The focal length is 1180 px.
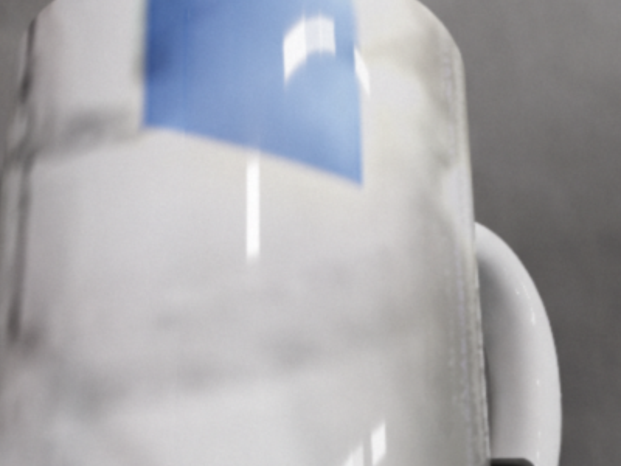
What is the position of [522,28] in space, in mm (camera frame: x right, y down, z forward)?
(61, -59, 343)

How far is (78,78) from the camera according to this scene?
0.535 ft

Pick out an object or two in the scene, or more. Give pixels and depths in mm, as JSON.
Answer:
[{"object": "white mug", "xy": [218, 272], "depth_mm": 144}]

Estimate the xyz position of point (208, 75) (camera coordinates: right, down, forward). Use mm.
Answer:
(-14, -21, 156)

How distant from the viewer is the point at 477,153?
0.323 m

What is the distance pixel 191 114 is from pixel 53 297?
3.0 cm

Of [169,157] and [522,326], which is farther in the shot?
[522,326]

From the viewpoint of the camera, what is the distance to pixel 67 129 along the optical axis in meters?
0.160

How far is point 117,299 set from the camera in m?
0.145

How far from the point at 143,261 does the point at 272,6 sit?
41mm

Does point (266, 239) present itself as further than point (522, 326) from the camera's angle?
No

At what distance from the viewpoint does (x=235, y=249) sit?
14.5cm

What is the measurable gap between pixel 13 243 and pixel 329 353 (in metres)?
0.050

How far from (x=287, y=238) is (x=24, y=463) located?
0.042 m

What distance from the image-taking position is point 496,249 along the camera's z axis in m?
0.216

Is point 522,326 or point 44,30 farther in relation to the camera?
point 522,326

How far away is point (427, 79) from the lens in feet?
0.562

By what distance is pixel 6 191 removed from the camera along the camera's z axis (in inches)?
6.71
